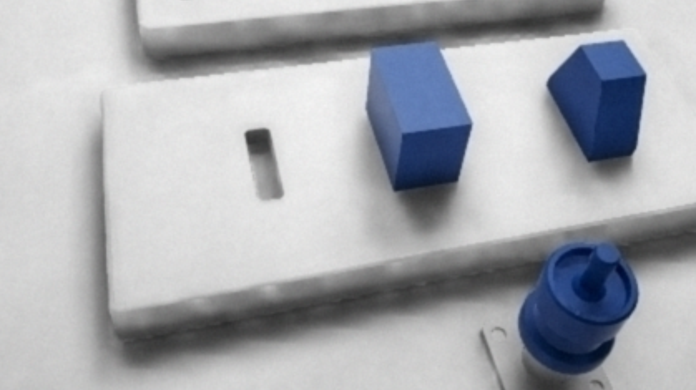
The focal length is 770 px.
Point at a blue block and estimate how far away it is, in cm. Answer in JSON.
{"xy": [610, 130], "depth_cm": 14.3}
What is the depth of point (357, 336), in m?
0.127
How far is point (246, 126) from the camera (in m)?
0.143
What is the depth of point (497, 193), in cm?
13.9
